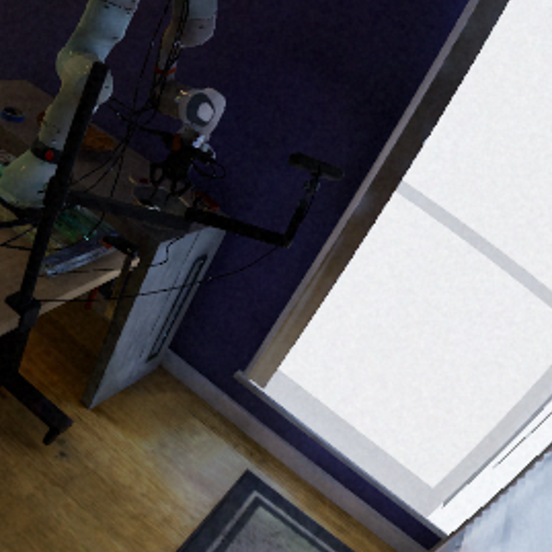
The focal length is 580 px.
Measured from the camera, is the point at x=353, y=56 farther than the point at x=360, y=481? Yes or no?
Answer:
No
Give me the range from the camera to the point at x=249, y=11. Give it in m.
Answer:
~1.85 m
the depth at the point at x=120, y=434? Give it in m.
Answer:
~1.97 m
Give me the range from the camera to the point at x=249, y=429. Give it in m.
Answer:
~2.29 m
